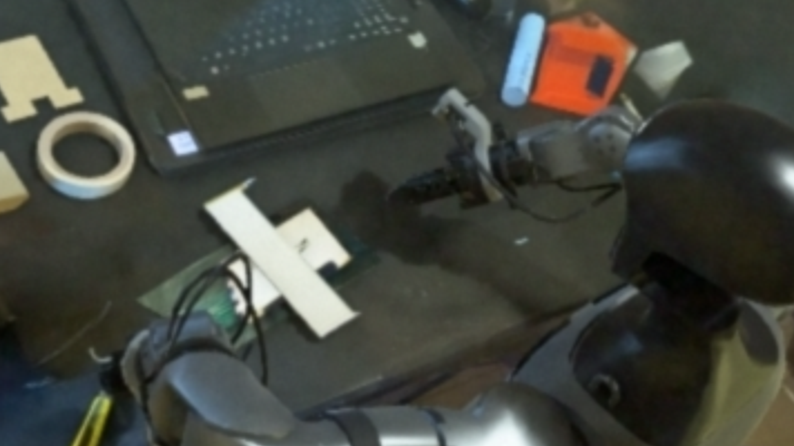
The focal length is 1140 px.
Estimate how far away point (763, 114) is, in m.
0.674
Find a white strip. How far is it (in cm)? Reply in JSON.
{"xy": [266, 246], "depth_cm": 116.9}
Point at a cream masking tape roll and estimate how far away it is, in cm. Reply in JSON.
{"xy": [94, 190], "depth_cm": 115.8}
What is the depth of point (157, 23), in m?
1.294
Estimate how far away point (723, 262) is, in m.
0.642
